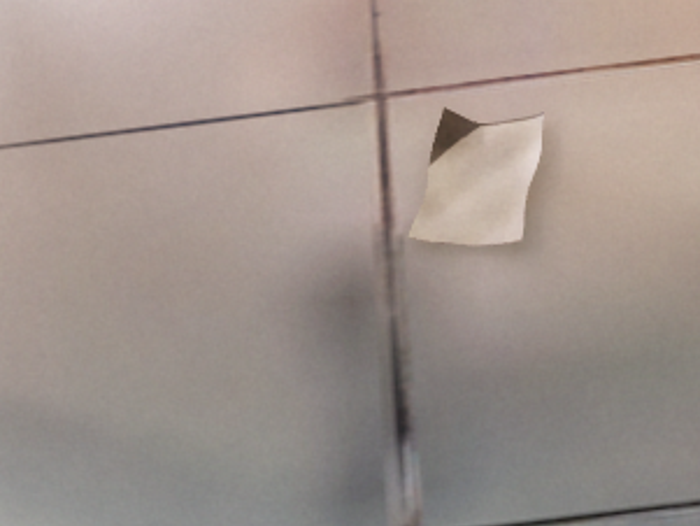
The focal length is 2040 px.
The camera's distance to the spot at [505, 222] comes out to 39.9 inches.
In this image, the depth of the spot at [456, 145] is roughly 41.9 inches.
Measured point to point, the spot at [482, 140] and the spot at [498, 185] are 1.6 inches apart.
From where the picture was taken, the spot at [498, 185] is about 40.8 inches away.
